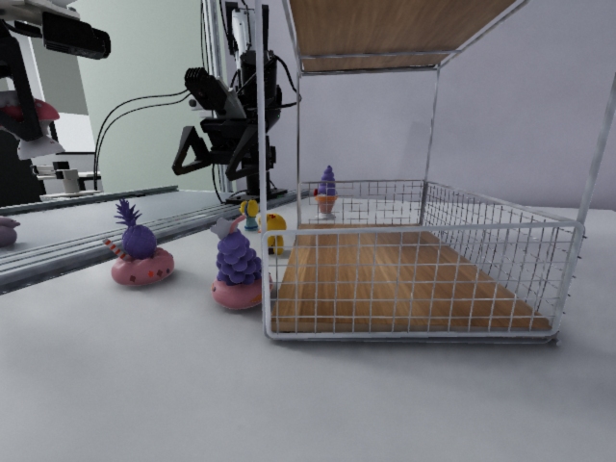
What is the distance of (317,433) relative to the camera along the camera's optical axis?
5.41 inches

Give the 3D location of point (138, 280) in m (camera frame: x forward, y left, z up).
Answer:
(0.294, 0.172, -0.050)

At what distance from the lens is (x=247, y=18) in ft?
1.924

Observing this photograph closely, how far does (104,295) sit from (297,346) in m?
0.206

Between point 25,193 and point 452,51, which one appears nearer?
point 452,51

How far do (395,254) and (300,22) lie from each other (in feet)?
0.816

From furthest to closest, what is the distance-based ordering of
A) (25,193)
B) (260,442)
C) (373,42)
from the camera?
1. (25,193)
2. (373,42)
3. (260,442)

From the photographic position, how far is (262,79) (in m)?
0.161

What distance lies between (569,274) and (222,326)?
9.28 inches

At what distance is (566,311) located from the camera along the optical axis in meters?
0.236

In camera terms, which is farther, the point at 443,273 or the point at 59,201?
the point at 59,201

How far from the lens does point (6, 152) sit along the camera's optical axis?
5.298 ft

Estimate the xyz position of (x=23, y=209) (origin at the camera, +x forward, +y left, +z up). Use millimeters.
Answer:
(737, 720, 55)

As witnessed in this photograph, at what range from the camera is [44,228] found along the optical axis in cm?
57.2

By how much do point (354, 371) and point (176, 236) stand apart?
0.428 m

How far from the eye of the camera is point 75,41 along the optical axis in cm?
28.2

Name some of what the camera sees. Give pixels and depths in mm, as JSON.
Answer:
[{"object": "white wire shelf", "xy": [399, 286], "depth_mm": 252}, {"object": "purple pineapple toy", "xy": [144, 261], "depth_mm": 299}]

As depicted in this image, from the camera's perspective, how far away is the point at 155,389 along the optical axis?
16.6 cm
